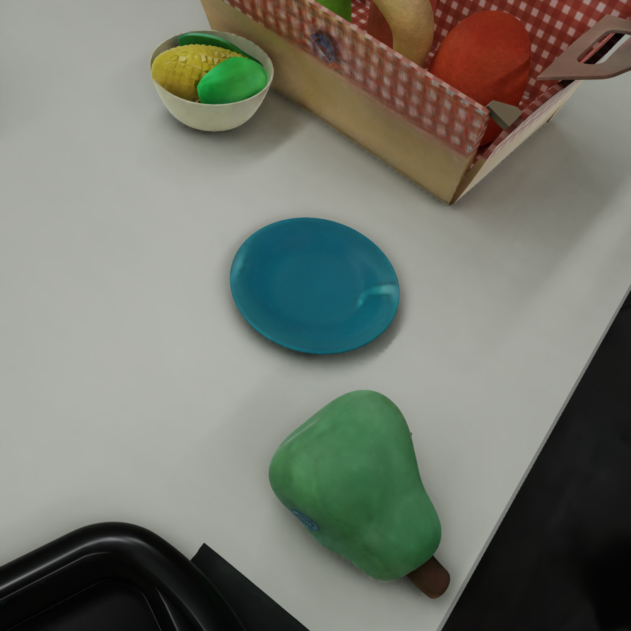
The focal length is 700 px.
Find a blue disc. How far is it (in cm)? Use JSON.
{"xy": [307, 293], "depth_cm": 40.5}
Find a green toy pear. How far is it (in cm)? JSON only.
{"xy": [351, 454], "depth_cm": 28.9}
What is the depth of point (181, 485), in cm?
33.4
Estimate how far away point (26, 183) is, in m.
0.433
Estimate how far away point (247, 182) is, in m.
0.458
